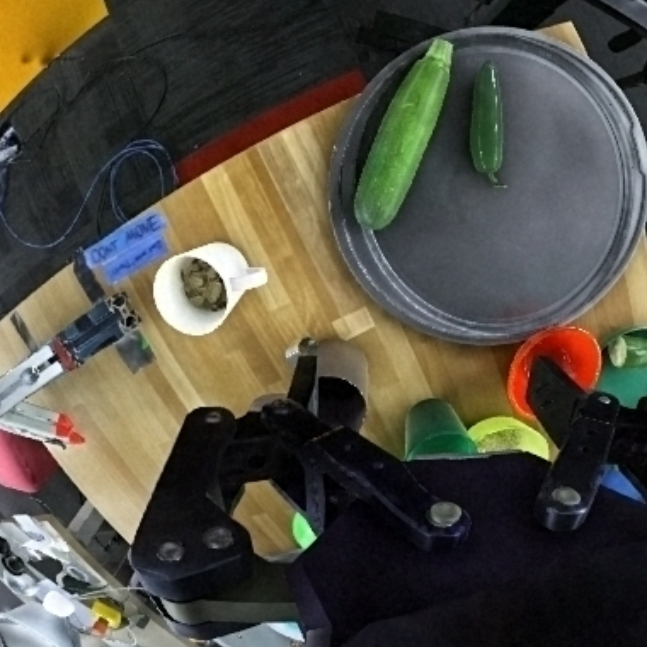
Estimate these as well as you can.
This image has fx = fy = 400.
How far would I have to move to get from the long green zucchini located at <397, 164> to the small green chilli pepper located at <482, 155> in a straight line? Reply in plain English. The small green chilli pepper located at <482, 155> lies at a distance from the long green zucchini located at <397, 164> of about 84 mm.
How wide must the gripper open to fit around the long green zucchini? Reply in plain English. The estimated width of the long green zucchini is 43 mm.
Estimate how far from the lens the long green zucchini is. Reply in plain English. The depth of the long green zucchini is 334 mm.
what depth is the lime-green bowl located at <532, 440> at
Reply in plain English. The lime-green bowl located at <532, 440> lies at roughly 444 mm from the camera.
